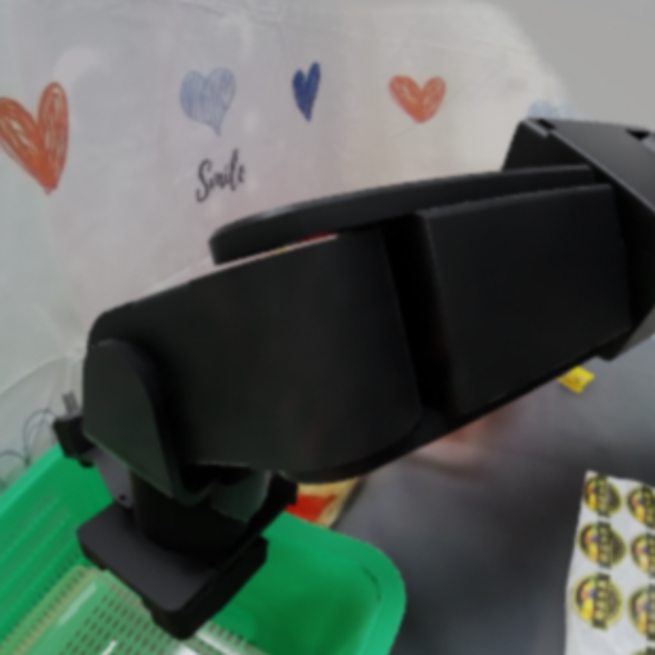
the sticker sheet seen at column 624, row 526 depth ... 328 mm.
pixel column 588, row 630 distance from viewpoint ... 249 mm.
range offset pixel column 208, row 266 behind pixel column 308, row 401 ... 357 mm.
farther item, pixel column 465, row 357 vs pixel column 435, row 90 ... Pixel column 435, row 90.
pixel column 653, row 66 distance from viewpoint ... 461 mm.
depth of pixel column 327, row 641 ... 241 mm.
